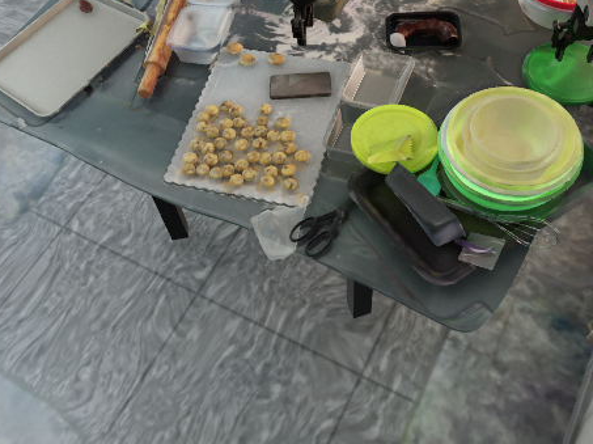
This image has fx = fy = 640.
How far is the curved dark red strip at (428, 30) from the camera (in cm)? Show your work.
Real span ~ 15.4 cm
Opposite edges: (390, 35), (453, 28)
Span in pixels = sqrt((453 - 390)**2 + (35 - 28)**2) = 63 px
Depth = focal length * real span / span in pixels = 640 * 15.4 / 63 = 156.4 cm
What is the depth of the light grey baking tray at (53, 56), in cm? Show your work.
Real span ~ 40.7 cm
Opposite edges: (10, 96), (115, 0)
Span in pixels = sqrt((115 - 10)**2 + (96 - 0)**2) = 142 px
Depth = focal length * real span / span in pixels = 640 * 40.7 / 142 = 183.4 cm
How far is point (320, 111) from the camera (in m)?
1.505
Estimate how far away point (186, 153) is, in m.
1.461
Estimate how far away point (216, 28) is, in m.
1.676
